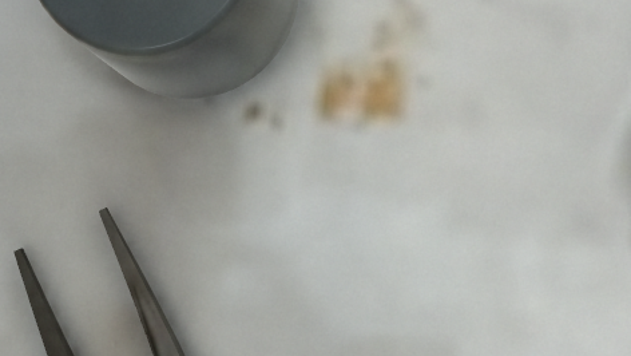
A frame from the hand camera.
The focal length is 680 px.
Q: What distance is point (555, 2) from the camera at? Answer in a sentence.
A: The depth is 7.0 inches.
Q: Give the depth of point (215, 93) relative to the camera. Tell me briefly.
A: Around 7.1 inches.
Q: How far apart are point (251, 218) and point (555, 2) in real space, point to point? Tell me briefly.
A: About 3.9 inches.
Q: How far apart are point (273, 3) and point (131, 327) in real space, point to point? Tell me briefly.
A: ~3.7 inches
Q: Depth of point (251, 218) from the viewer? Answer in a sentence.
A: That's 7.3 inches.
